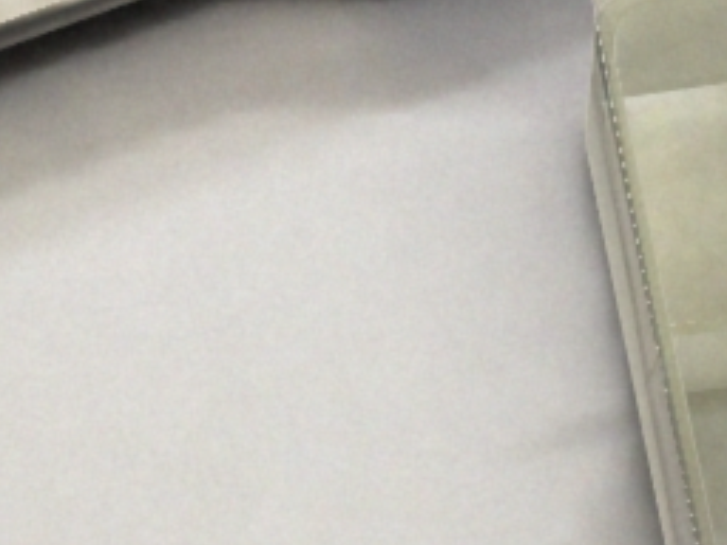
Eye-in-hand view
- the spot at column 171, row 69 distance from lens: 18 centimetres
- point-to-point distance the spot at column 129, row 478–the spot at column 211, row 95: 4 centimetres
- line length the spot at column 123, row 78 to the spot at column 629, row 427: 6 centimetres
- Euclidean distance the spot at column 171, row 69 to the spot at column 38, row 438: 4 centimetres
